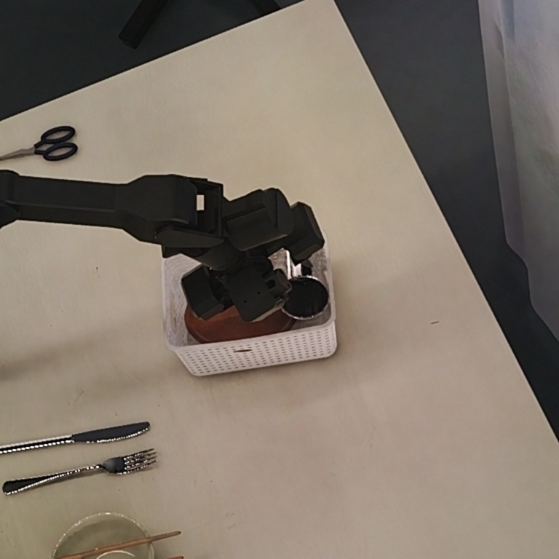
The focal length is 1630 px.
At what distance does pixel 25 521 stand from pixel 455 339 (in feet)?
1.912

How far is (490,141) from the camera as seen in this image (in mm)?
3107

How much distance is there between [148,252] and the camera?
220.4cm

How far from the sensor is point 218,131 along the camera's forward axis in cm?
228.7

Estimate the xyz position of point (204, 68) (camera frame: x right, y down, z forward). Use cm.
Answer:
(-10.8, -30.3, 235.0)

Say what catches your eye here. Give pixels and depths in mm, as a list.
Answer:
- silver fork [110,465]: 2041 mm
- scissors [61,128]: 2330 mm
- brown wooden utensil [130,544]: 1918 mm
- silver metal cutlery [101,435]: 2068 mm
- white basket [292,348]: 2086 mm

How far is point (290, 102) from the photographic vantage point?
7.515 ft

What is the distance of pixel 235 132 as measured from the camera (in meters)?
2.282

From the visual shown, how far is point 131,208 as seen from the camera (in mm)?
1793

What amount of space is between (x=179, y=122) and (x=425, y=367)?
535mm

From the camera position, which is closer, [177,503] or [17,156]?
[177,503]

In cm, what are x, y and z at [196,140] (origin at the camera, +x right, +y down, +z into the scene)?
(-11.6, -19.4, 228.6)

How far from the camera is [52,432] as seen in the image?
2088 millimetres

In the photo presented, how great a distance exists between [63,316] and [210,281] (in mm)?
295

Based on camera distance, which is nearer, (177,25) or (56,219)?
(56,219)

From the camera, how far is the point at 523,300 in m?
2.920

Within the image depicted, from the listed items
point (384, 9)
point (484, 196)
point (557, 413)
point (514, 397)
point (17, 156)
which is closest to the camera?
point (514, 397)

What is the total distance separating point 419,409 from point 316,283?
0.722 ft
